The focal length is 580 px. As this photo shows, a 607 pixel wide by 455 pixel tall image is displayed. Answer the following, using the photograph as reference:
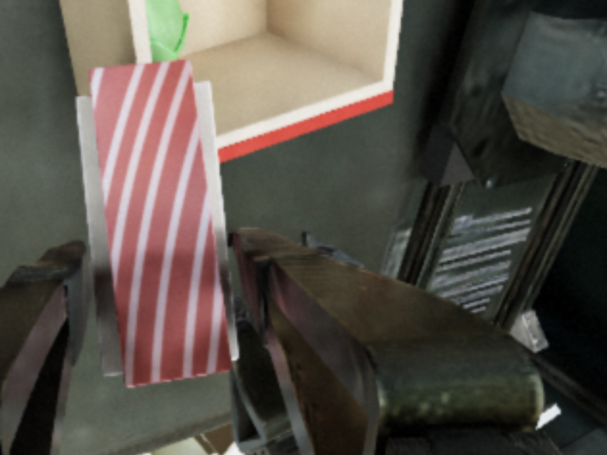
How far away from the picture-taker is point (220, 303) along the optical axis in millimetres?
134

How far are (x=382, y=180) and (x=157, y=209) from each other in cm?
34.0

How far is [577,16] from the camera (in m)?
0.376

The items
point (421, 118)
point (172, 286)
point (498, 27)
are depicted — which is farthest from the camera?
point (421, 118)

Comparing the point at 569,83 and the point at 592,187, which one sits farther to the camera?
the point at 592,187

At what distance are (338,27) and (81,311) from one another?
186mm

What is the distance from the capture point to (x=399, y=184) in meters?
0.474

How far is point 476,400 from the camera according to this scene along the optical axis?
0.275 feet

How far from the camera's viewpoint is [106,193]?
128 millimetres

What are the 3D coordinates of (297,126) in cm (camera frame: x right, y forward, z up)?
(-0.4, 23.8, 4.1)

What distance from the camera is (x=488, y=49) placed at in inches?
15.20

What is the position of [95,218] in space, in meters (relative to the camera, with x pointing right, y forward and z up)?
(-0.052, 0.137, 0.002)

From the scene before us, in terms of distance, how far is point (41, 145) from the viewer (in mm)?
269

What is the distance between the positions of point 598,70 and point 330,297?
0.326m

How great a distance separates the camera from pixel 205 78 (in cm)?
25.8

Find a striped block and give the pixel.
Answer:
(172, 344)

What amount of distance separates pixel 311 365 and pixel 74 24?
0.583ft
